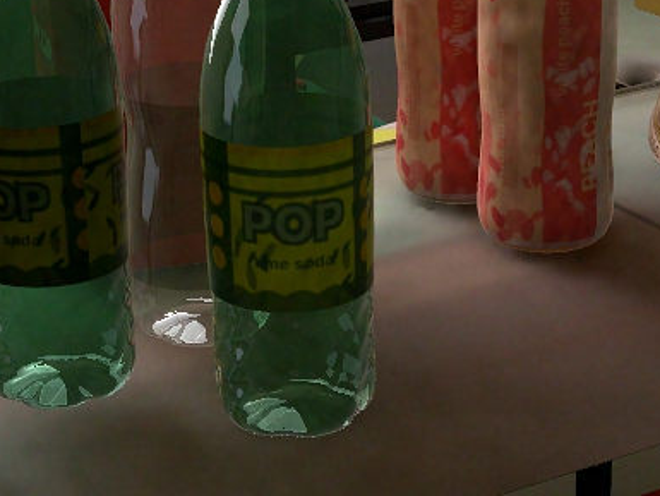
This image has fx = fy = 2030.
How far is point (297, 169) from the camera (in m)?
0.747
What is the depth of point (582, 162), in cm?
94.3
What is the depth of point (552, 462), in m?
0.771
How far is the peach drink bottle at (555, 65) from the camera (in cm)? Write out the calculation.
Actual size: about 6.4 cm
Edges: (478, 65), (616, 65)
Apparent size = 616 - 478 = 138 px
Depth = focal length * actual size / apparent size = 2030 * 6.4 / 138 = 94.1 cm
